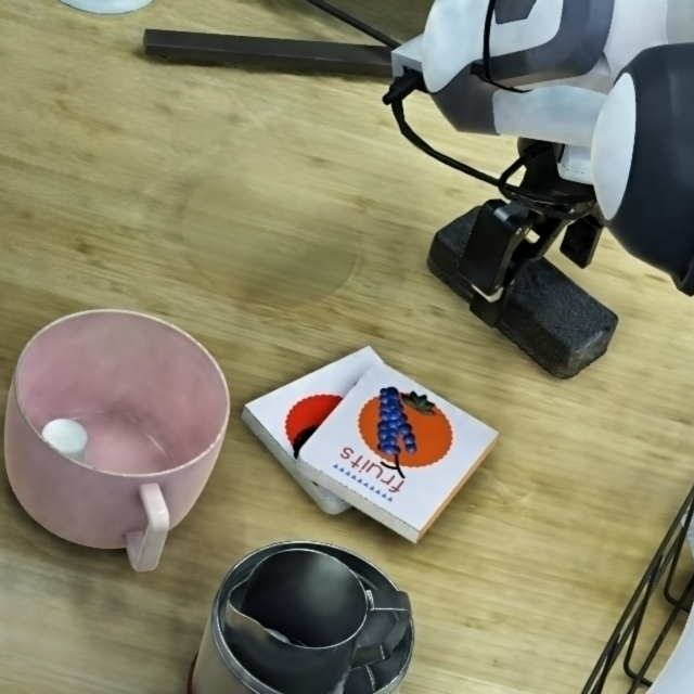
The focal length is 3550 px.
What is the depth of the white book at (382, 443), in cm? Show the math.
Physical size ≈ 9.2 cm
Edges: (331, 412), (459, 489)
Apparent size = √((459 - 331)² + (489 - 412)²) = 149 px
Distance = focal length · physical size / apparent size = 3550 · 9.2 / 149 = 219.2 cm
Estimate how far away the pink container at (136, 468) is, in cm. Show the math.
Physical size ≈ 14.3 cm
Edges: (60, 537), (158, 317)
Apparent size = √((158 - 60)² + (537 - 317)²) = 241 px
Distance = focal length · physical size / apparent size = 3550 · 14.3 / 241 = 210.6 cm
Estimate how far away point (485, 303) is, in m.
2.218
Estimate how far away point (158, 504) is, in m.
2.005
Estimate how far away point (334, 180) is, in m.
2.327
